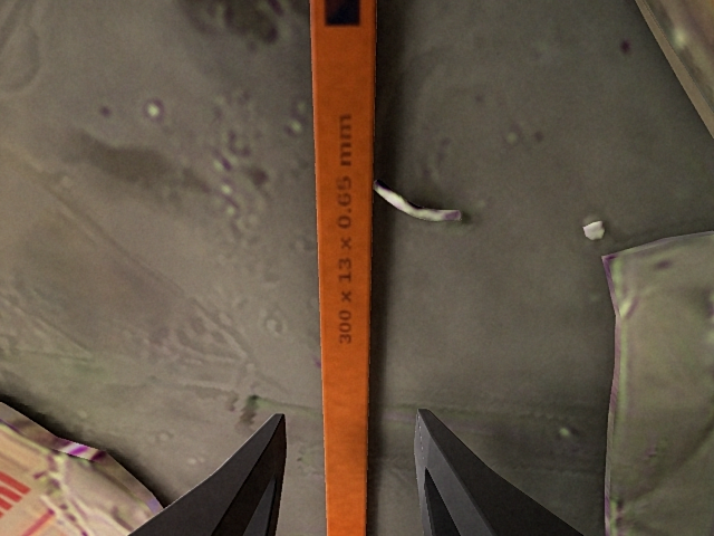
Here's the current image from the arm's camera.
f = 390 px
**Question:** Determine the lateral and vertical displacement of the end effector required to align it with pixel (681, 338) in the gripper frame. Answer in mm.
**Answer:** right by 100, up by 19

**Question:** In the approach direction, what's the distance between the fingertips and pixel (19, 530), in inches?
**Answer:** 0.6

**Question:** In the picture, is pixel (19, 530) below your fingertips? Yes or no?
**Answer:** Yes.

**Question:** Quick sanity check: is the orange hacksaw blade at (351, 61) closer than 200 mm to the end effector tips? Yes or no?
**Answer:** Yes.

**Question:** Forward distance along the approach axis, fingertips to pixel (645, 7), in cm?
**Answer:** 1.8

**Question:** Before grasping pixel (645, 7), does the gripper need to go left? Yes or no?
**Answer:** No.

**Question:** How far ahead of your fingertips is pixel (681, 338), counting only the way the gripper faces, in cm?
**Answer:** 1.6

